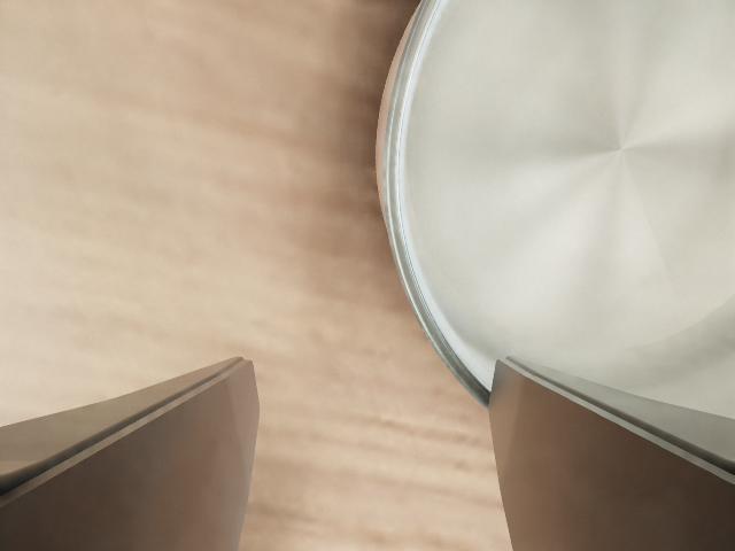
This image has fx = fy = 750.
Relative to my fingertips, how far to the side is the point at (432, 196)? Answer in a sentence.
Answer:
To be in line with the point at (432, 196), the fingertips should slide 1.1 centimetres right.
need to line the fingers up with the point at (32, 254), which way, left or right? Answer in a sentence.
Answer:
Horizontally, the point at (32, 254) is offset from the gripper to the left.
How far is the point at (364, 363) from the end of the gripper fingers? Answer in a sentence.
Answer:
From the fingertips, the distance to the point at (364, 363) comes to 3.4 centimetres.
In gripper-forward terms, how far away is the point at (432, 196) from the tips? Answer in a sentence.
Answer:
The approach depth from the fingertips to the point at (432, 196) is about 4.0 centimetres.
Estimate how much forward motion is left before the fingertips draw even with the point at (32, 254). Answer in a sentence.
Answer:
Only counting the approach direction, the point at (32, 254) is forward of the fingertip plane by 2.8 centimetres.
